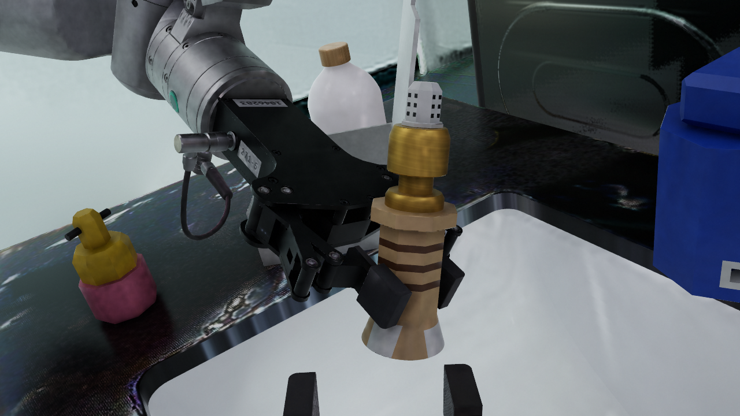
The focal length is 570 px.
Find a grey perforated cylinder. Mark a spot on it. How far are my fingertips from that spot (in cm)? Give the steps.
Where the fingertips would meet: at (381, 402), depth ≈ 16.6 cm
Grey perforated cylinder: at (424, 115), depth ≈ 21.7 cm
Ahead = object depth − fingertip depth = 21.7 − 16.6 = 5.1 cm
Right of the fingertips ≈ 1.7 cm
Down from the fingertips ≈ -9.1 cm
Straight-line distance = √(ahead² + right² + down²) = √(5.1² + 1.7² + (-9.1)²) = 10.6 cm
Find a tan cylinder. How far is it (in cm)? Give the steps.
Pixel: (418, 250)
Edges: (402, 359), (421, 128)
Span in pixels = √((421 − 402)² + (359 − 128)²) = 232 px
Physical span ≈ 9.3 cm
Distance from the camera = focal length × physical span / span in pixels = 570 × 9.3 / 232 = 22.8 cm
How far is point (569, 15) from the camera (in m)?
0.766
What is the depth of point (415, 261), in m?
0.225
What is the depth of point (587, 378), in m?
0.438
